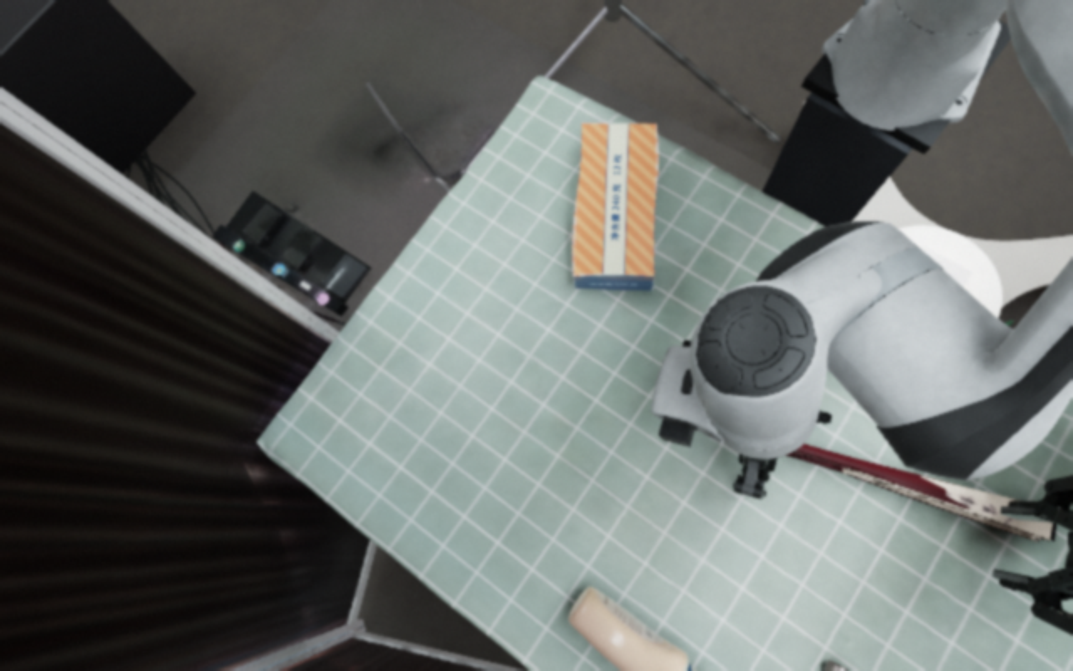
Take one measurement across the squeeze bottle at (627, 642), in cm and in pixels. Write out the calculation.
True size ≈ 5.1 cm
Endpoints: (612, 664), (642, 622)
Size in pixels = sqrt((642 - 612)^2 + (664 - 622)^2) = 52 px
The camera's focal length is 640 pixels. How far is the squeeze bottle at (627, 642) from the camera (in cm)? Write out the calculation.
Distance from the camera = focal length * true size / size in pixels = 640 * 5.1 / 52 = 62.8 cm
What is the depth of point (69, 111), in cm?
154.8
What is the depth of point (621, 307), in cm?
75.6
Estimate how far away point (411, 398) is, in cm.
75.0
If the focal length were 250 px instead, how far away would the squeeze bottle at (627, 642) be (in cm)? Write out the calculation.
Distance from the camera = focal length * true size / size in pixels = 250 * 5.1 / 52 = 24.5 cm
